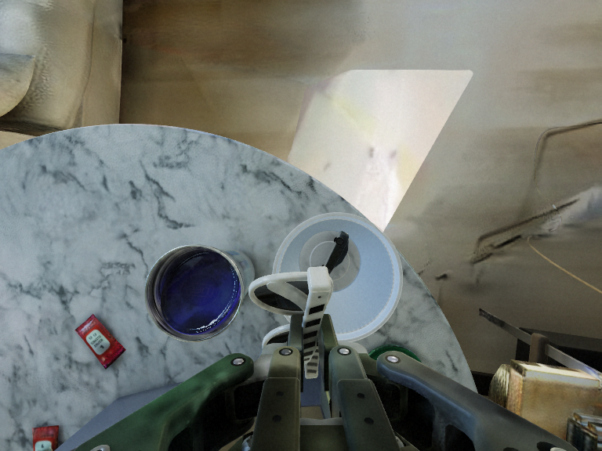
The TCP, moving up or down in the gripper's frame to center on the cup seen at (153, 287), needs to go 17 mm down.
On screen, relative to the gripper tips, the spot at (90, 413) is lower.
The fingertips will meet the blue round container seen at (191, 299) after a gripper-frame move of 117 mm left, 28 mm down and 121 mm forward.
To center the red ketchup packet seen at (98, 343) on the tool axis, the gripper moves 293 mm left and 132 mm down.
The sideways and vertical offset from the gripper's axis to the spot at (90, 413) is 310 mm left and 237 mm down.
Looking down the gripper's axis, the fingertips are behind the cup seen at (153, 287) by 123 mm.
